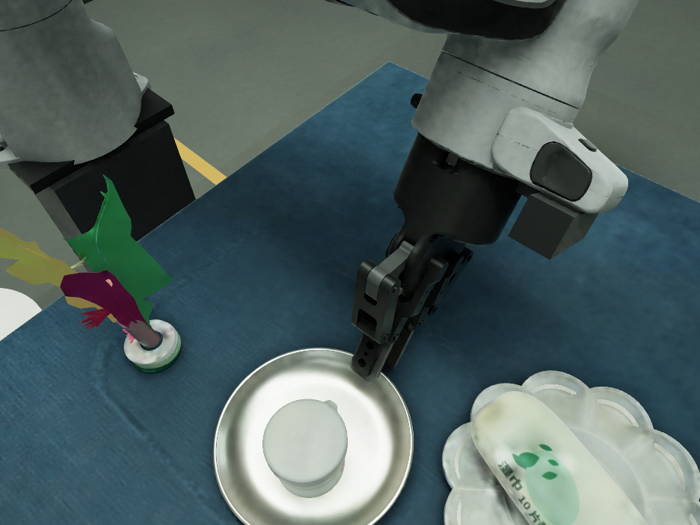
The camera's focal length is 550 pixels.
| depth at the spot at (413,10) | 24.4 cm. |
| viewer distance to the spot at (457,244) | 38.0 cm. |
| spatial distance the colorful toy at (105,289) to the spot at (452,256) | 22.7 cm. |
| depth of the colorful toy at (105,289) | 35.7 cm. |
